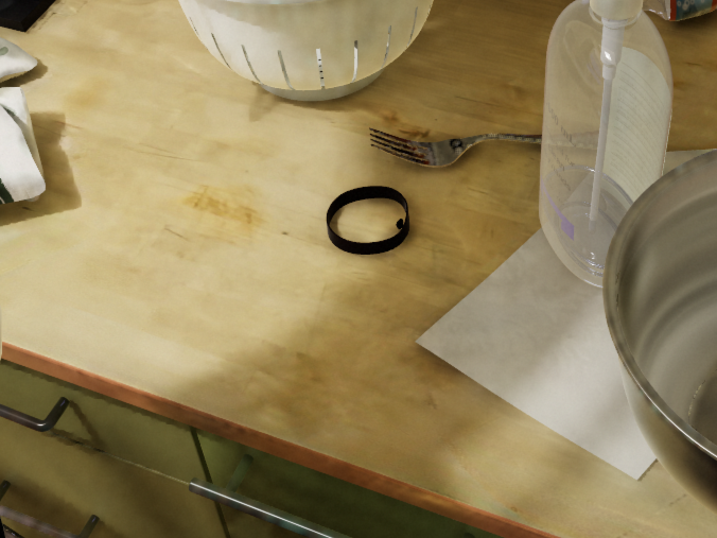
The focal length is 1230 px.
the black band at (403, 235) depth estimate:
35.2 inches.
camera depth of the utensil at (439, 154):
37.3 inches.
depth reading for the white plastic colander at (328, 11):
34.4 inches.
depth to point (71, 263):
35.8 inches.
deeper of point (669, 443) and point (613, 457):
Point (613, 457).
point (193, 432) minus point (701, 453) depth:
11.5 inches.
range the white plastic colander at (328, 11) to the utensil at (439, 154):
5.8 inches.
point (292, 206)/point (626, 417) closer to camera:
Point (626, 417).
